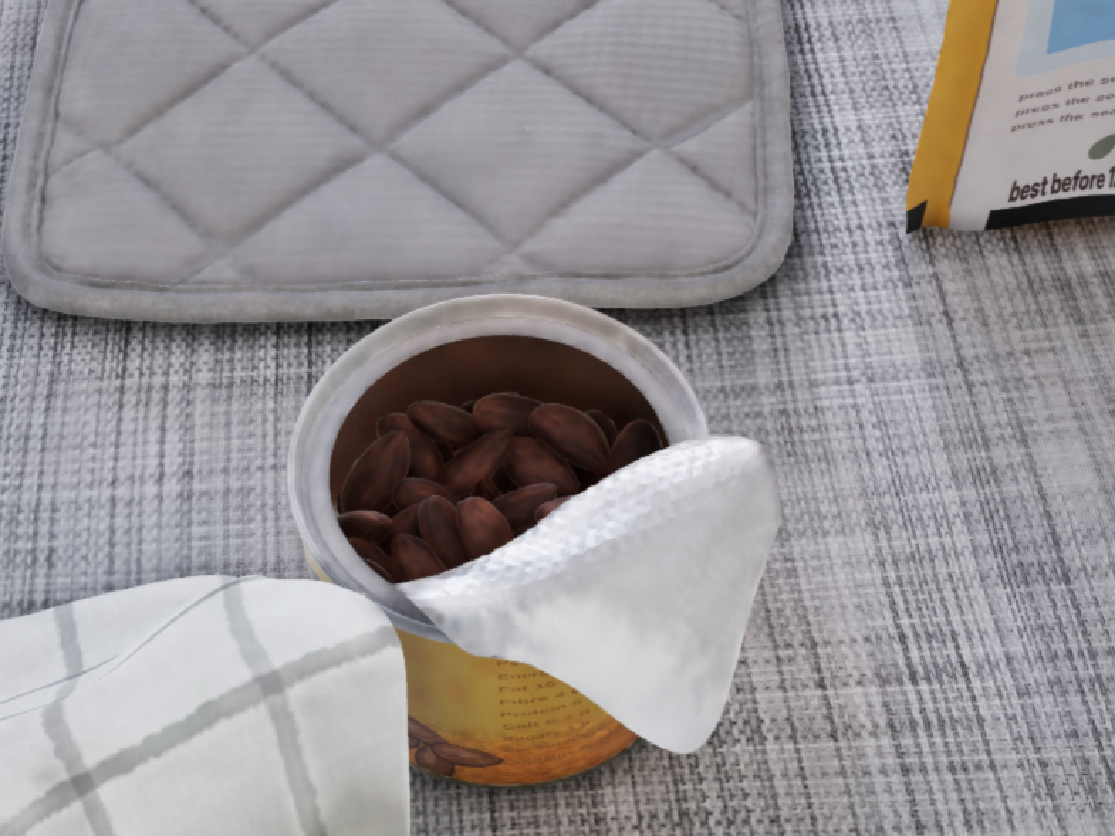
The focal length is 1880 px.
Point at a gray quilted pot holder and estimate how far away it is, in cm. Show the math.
Pixel: (389, 151)
Edges: (29, 77), (785, 53)
Span in the image = sqrt((785 - 29)^2 + (77 - 53)^2) = 756 px
Actual span ≈ 21.3 cm
Distance = focal length * actual span / span in the image = 1880 * 21.3 / 756 = 53.0 cm
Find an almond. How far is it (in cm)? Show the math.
Pixel: (584, 453)
Edges: (534, 409), (607, 458)
Span in the image = sqrt((607 - 534)^2 + (458 - 409)^2) = 88 px
Actual span ≈ 2.0 cm
Distance = focal length * actual span / span in the image = 1880 * 2.0 / 88 = 42.7 cm
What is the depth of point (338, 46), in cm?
52.7
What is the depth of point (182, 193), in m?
0.499
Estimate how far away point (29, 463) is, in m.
0.461
